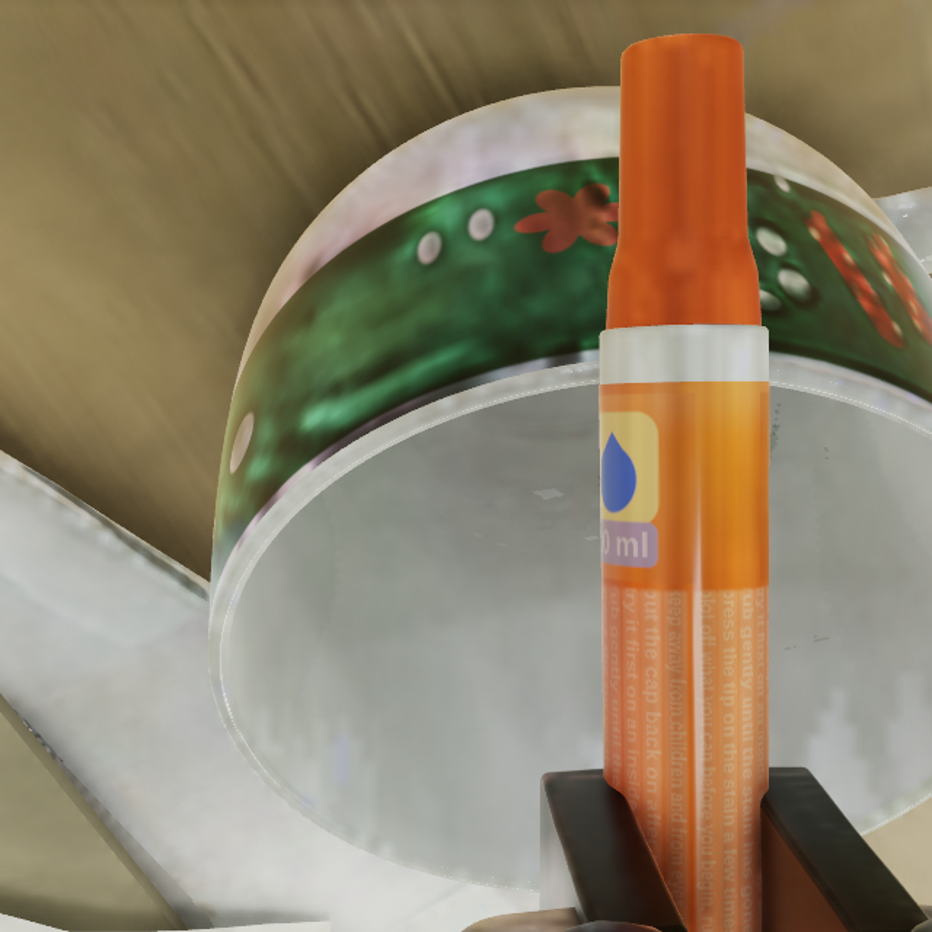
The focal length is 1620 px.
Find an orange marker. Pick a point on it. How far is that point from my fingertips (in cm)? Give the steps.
Where the fingertips would meet: at (672, 858), depth ≈ 16.7 cm
Orange marker: at (715, 584), depth ≈ 15.2 cm
Forward = object depth - fingertip depth = 15.2 - 16.7 = -1.5 cm
Right of the fingertips ≈ 0.0 cm
Down from the fingertips ≈ -2.9 cm
Straight-line distance = √(forward² + right² + down²) = √((-1.5)² + 0.0² + (-2.9)²) = 3.3 cm
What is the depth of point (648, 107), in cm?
15.5
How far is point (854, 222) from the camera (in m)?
0.224
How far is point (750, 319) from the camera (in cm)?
15.4
